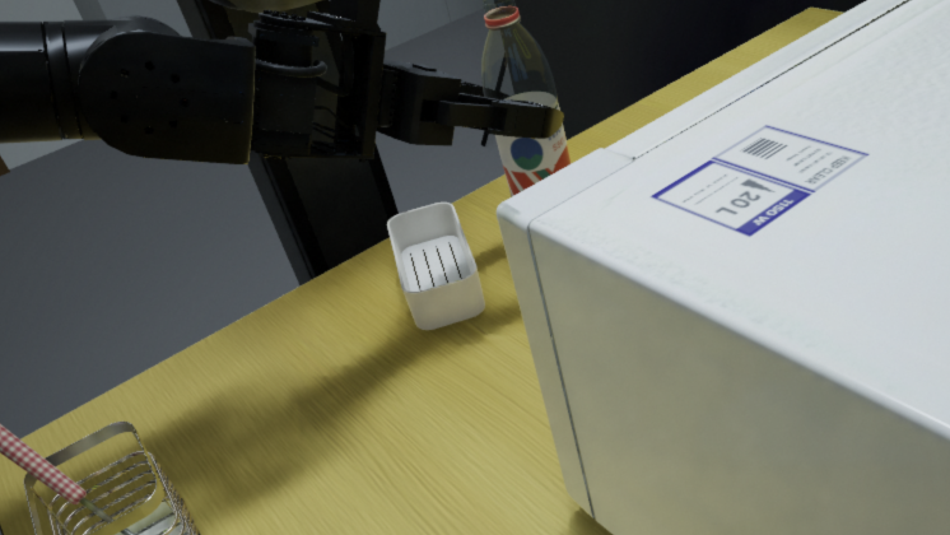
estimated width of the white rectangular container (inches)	2.9
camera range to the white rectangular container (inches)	31.6
